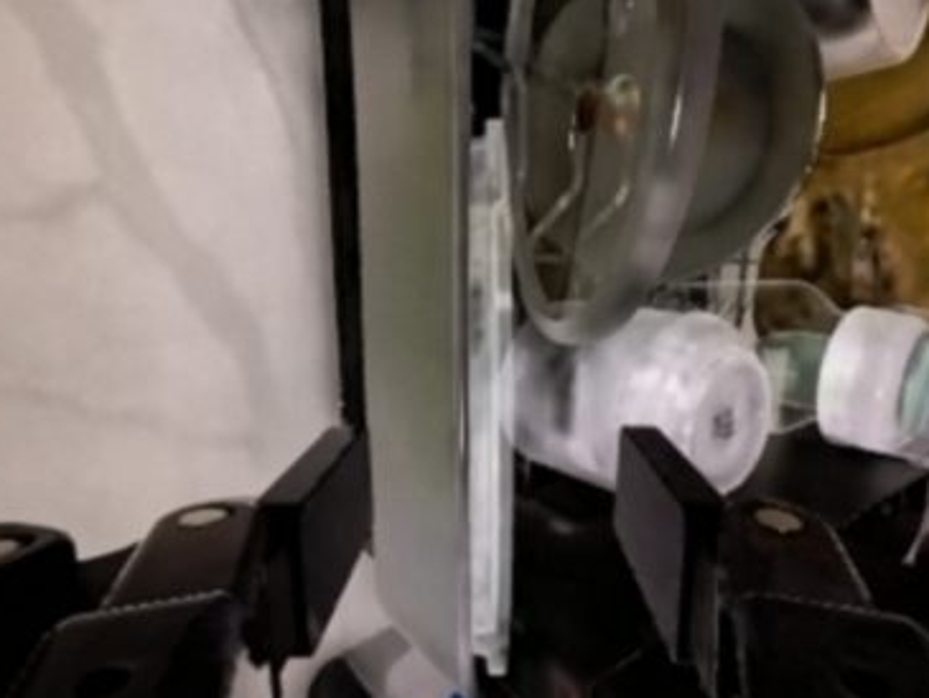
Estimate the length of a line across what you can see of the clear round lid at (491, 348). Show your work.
Real size ~ 12.3 cm
Opposite edges: (491, 119), (491, 674)
Size in the image = 674 - 119 = 555 px
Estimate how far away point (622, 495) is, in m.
0.101
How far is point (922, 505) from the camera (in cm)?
33.7
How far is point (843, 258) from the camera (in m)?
0.323
